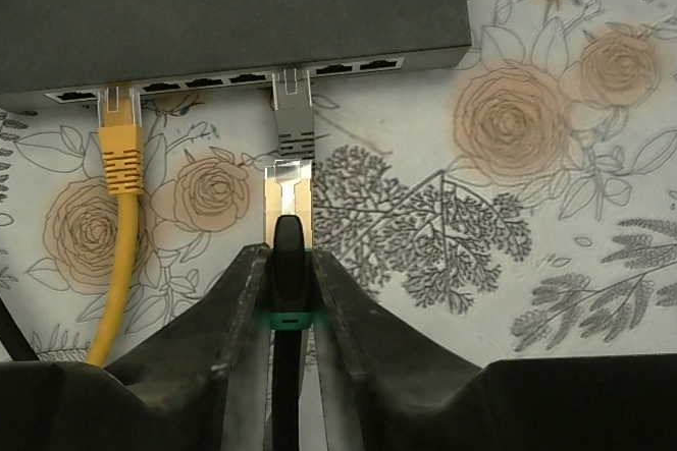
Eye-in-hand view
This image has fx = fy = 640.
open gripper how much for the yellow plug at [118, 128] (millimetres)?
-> 14mm
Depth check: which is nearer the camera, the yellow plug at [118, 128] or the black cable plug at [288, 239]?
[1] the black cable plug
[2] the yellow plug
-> 1
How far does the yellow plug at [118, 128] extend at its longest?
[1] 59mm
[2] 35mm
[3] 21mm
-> 2
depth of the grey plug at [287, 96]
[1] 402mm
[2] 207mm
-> 2
